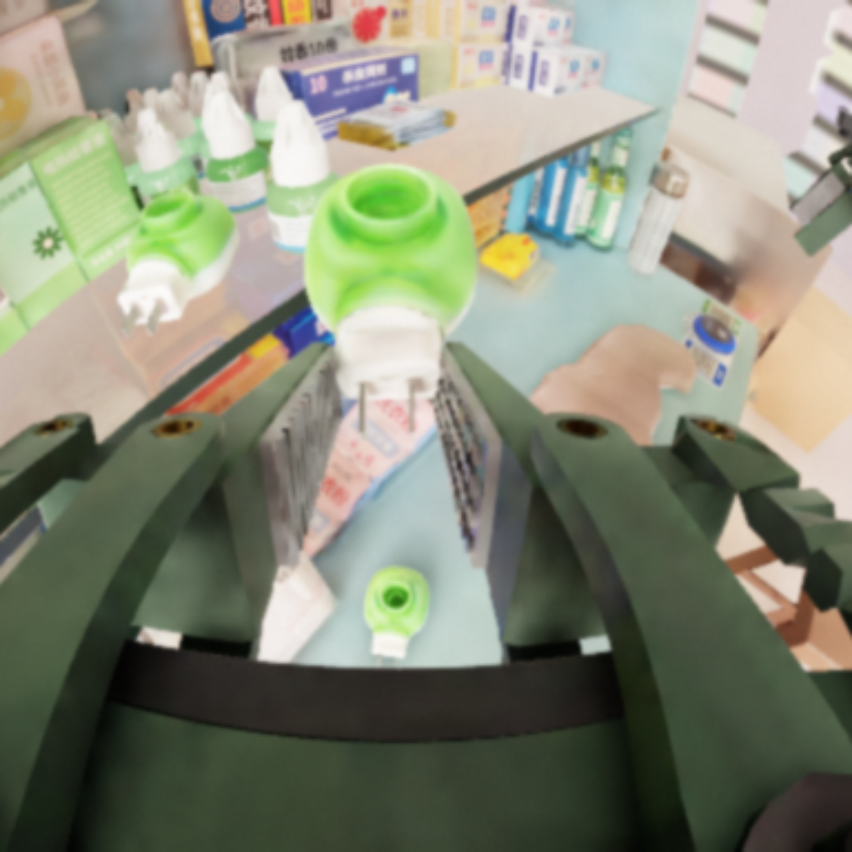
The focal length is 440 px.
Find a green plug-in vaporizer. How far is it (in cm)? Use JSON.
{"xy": [400, 293], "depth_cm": 10.8}
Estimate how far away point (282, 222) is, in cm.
19.3
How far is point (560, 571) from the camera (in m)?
0.046
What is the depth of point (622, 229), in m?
0.655
